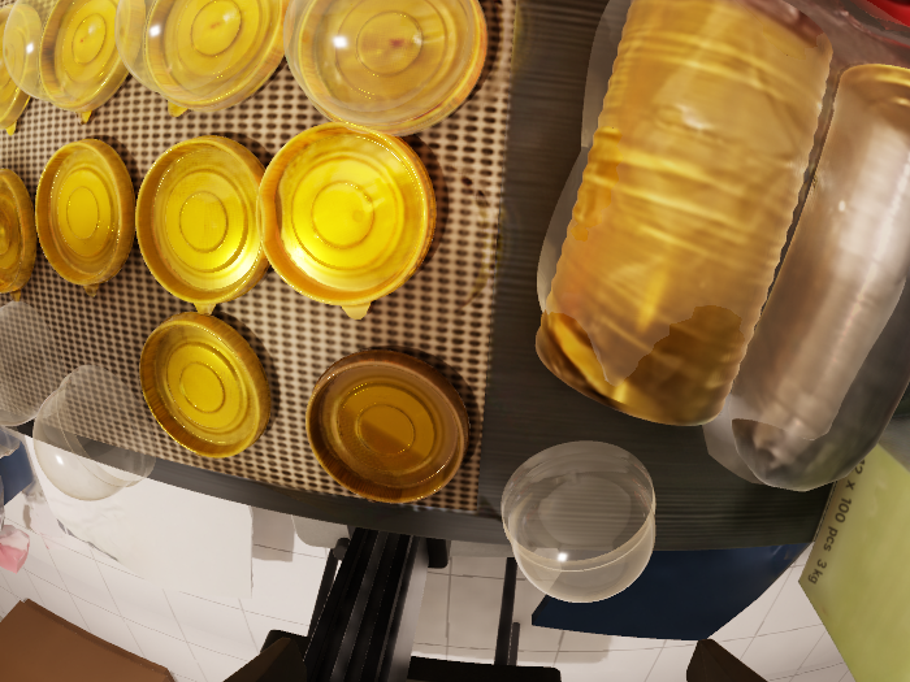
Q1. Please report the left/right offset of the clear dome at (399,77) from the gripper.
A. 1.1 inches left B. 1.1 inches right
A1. A

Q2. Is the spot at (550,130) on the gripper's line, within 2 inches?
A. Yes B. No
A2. B

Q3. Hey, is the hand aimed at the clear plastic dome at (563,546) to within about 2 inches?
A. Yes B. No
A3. A

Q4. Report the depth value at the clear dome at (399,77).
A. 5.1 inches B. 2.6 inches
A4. A

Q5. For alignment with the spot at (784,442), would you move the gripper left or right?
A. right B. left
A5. A

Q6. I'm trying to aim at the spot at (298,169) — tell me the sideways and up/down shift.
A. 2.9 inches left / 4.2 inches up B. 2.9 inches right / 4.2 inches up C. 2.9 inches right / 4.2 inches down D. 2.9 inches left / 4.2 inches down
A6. A

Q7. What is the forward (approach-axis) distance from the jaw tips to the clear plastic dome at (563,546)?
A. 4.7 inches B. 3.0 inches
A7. B

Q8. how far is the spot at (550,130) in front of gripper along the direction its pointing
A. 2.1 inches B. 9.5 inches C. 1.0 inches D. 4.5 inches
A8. D

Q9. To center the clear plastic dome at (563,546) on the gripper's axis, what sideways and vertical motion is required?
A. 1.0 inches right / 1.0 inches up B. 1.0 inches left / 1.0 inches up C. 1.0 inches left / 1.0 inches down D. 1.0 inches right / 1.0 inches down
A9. D

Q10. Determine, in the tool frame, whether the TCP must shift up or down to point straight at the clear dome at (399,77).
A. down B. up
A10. B

